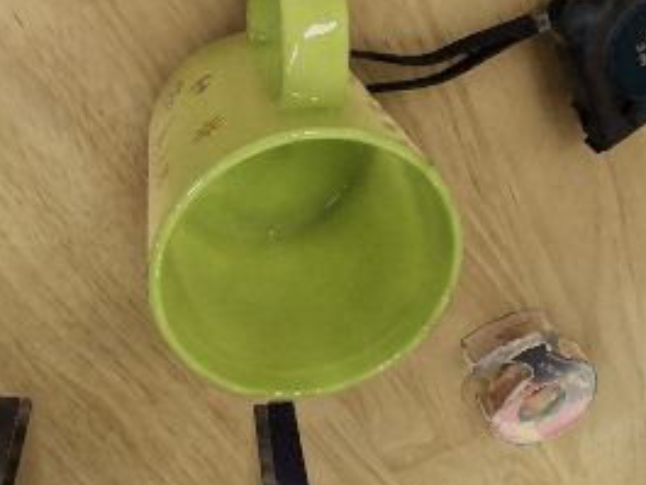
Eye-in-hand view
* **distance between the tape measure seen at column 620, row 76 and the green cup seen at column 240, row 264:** 15.9 centimetres
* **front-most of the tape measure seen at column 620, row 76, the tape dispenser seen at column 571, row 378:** the tape measure
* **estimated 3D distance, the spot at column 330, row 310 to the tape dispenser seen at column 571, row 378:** 17.8 centimetres
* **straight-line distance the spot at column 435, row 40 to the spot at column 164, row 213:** 13.9 centimetres
